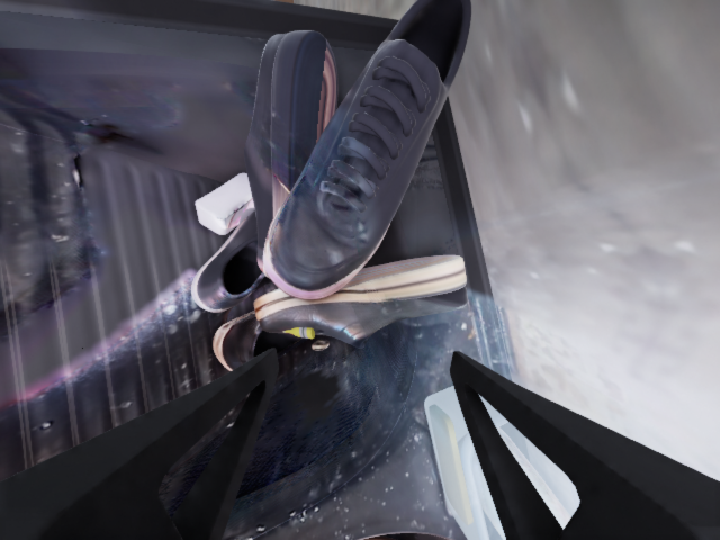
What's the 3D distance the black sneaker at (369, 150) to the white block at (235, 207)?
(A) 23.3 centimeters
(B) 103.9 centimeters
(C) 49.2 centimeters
A
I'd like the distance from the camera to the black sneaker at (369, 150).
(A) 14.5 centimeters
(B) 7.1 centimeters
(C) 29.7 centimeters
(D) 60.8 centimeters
A
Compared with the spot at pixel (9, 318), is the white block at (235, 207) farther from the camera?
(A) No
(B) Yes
B
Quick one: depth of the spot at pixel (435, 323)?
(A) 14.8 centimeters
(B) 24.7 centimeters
B
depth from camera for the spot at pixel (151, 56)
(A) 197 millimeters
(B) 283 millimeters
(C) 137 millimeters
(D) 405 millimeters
A
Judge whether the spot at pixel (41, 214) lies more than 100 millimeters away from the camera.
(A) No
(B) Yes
B
